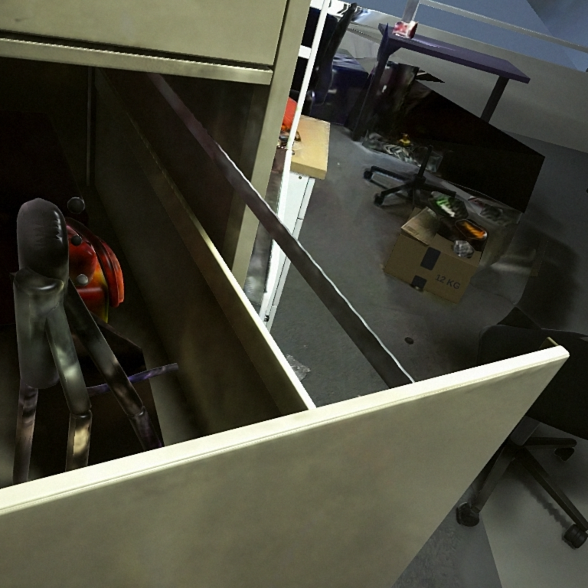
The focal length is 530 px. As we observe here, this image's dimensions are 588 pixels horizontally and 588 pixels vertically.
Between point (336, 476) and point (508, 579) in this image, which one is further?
point (508, 579)

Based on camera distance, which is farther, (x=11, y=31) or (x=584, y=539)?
(x=584, y=539)

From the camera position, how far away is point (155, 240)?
52.3 cm

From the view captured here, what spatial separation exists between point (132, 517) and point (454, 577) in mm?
1695

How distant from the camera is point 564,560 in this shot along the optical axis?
5.476 ft

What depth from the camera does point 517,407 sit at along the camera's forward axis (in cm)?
18.1

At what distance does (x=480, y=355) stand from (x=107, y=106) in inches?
53.59

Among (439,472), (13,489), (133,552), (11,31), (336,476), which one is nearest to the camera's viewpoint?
(13,489)

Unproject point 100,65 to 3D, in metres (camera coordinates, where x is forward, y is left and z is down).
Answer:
(0.273, 0.100, -0.119)

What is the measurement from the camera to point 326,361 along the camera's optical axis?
2.127m

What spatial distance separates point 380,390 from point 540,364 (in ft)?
6.435

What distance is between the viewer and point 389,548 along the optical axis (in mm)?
220

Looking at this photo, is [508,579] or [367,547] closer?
[367,547]

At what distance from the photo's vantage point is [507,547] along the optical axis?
165.4 centimetres

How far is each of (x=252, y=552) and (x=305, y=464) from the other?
4.1 cm

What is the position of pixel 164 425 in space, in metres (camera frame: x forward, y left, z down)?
(0.461, 0.113, 0.115)

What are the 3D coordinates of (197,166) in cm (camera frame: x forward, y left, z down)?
(44.6, 8.2, -10.8)

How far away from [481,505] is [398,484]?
66.17 inches

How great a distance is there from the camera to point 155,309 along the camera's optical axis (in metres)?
0.550

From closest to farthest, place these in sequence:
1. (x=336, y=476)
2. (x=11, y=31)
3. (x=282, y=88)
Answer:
(x=336, y=476), (x=11, y=31), (x=282, y=88)

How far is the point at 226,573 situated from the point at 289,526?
0.076 feet

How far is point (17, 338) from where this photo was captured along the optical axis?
0.241 meters

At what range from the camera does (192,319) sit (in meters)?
0.451
